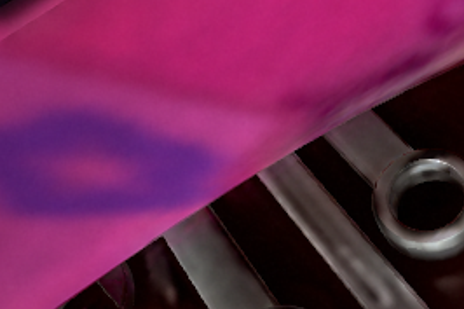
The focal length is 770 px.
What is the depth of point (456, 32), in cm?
7.3
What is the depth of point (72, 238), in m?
0.062
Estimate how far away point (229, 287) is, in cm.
13.3
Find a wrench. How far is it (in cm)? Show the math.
Location: (398, 171)
Endpoints: (371, 206), (457, 153)
Size in pixels = √((457 - 371)² + (206 - 153)²) = 101 px
Actual size ≈ 1.6 cm
Distance = focal length × actual size / size in pixels = 770 × 1.6 / 101 = 12.2 cm
